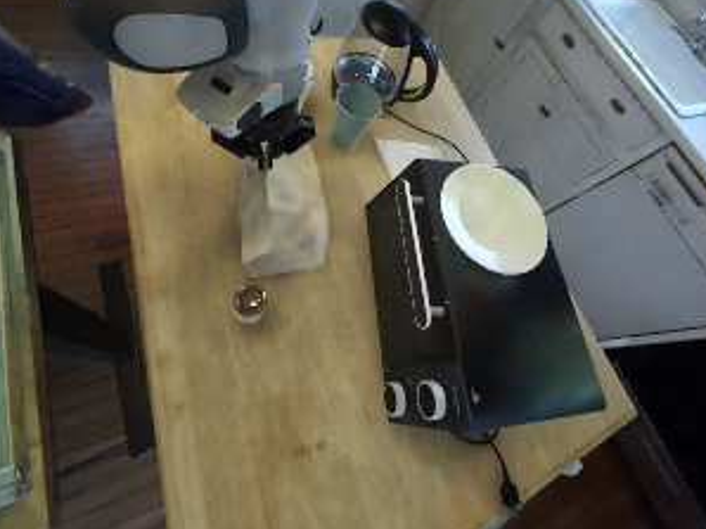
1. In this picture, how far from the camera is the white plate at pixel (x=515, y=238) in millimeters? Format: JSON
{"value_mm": 517}
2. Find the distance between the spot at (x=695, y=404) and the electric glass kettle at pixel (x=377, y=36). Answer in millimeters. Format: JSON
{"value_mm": 1684}
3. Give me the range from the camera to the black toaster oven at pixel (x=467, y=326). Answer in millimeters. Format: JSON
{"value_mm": 462}
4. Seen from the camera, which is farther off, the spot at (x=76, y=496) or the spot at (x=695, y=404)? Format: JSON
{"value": "spot at (x=695, y=404)"}
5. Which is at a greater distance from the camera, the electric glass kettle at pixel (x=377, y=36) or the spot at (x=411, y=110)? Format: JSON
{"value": "spot at (x=411, y=110)"}
